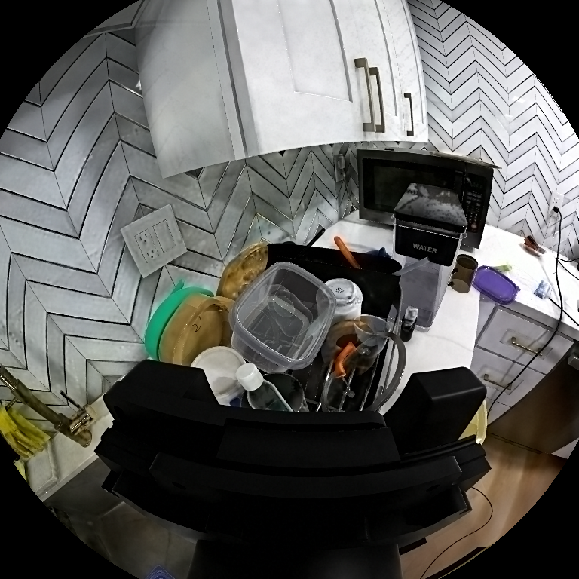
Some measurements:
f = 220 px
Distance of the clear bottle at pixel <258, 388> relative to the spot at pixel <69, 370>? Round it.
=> 20 in
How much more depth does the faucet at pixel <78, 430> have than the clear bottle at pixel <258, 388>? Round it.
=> 2 in
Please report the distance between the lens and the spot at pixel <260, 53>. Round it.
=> 6 in
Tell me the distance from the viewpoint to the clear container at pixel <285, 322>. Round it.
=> 13 in
